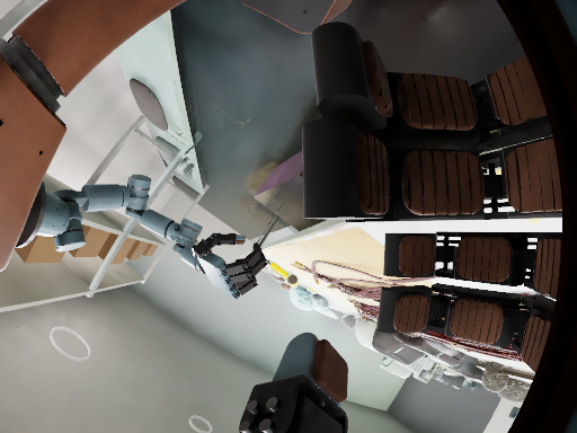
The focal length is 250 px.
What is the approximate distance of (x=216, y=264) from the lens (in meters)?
0.553

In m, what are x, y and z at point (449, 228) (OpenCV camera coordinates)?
(0.194, 0.014, 0.263)

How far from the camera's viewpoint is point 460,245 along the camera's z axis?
89 millimetres

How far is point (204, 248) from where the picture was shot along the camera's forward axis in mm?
573

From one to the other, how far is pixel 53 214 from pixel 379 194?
629 millimetres

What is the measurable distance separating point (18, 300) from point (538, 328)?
1.994 metres

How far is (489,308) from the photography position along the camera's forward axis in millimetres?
72

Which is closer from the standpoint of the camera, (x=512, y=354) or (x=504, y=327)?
(x=504, y=327)

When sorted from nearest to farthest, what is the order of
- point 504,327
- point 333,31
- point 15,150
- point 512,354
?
point 333,31 < point 504,327 < point 15,150 < point 512,354

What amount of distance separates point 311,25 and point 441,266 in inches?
26.55

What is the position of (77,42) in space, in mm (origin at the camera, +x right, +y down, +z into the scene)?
(-280, -231, 193)

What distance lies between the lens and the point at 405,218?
0.208ft

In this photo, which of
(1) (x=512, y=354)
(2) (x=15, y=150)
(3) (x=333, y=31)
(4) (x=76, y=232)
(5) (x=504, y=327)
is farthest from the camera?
(4) (x=76, y=232)

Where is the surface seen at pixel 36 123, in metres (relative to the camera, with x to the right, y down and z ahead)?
(-0.330, -0.122, 0.196)

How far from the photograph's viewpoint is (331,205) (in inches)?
1.80

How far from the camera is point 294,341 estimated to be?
85mm

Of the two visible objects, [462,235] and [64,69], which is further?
[64,69]

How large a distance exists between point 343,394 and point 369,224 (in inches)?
13.31

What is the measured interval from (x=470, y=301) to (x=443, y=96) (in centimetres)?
7.9

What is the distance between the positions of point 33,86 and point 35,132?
0.064 m

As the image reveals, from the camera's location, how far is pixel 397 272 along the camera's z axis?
10.2 centimetres

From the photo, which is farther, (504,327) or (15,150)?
(15,150)

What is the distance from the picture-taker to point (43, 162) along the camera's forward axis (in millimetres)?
248
